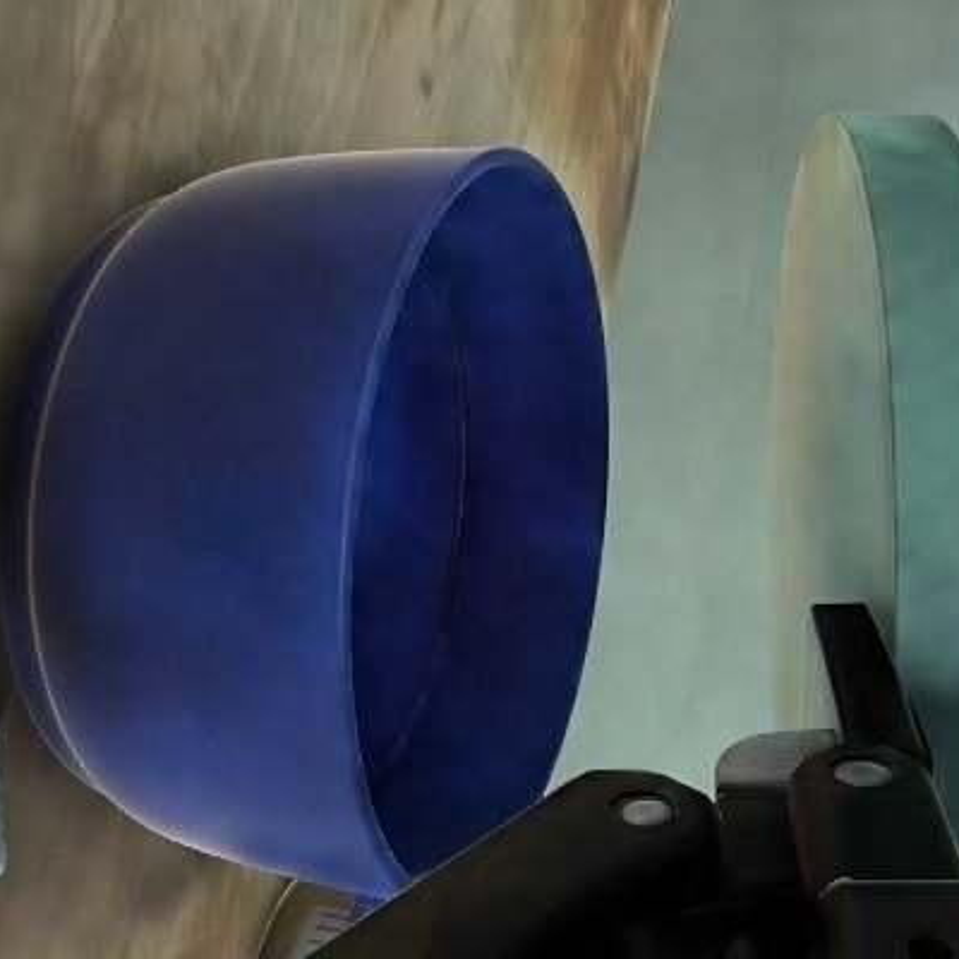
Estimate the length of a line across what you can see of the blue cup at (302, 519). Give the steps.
Real size ≈ 9.2 cm
Opposite edges: (302, 156), (302, 879)
Size in pixels = 879 - 156 = 723 px
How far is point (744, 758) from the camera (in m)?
0.134
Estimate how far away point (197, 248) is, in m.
0.182
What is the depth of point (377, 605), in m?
0.267
